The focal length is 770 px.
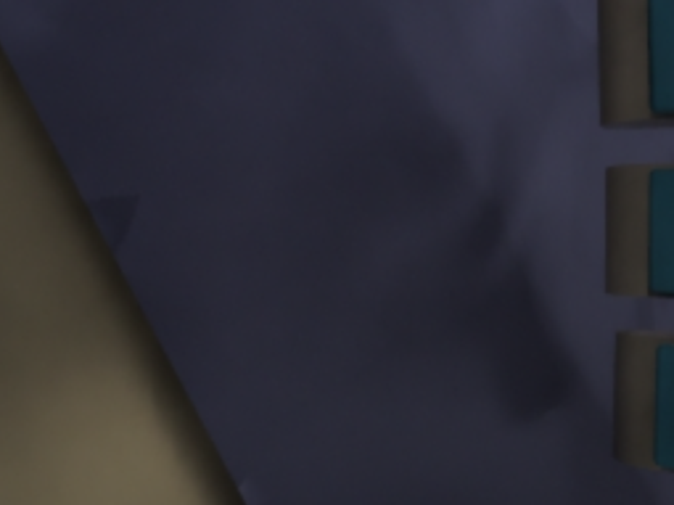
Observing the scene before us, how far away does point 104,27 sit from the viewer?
11.2 cm

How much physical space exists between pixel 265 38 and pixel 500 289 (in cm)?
7.5

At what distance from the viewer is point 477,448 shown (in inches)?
6.01

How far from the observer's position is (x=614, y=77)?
0.139 m

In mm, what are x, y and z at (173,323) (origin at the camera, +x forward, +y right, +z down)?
(110, -23, 10)

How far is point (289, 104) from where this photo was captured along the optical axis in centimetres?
13.5

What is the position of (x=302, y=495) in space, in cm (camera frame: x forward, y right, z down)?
(12.0, -0.5, 3.7)

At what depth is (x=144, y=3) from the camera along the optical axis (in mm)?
118

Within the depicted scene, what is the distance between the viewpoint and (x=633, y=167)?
0.143 meters

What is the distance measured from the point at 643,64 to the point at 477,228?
0.159ft

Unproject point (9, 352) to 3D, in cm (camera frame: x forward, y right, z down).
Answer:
(10.3, -4.4, 1.3)

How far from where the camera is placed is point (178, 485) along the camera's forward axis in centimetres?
11.8

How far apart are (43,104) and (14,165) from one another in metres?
0.012

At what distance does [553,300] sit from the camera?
184mm

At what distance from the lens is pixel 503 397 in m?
0.162
